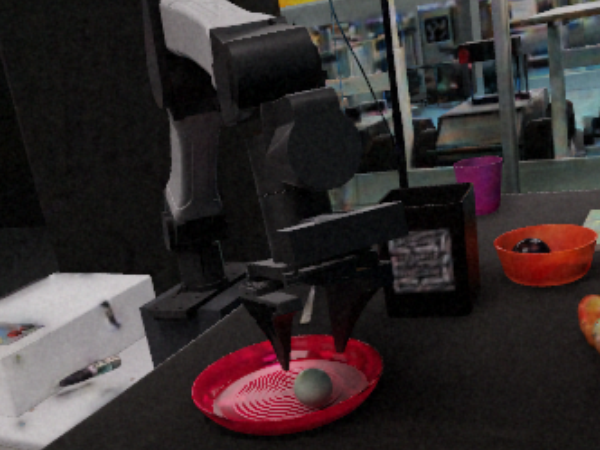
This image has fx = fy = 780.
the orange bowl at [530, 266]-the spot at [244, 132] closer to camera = The orange bowl at [530, 266]
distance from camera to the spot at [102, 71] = 2.1 meters
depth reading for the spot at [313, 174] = 0.5 meters
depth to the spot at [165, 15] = 0.8 meters
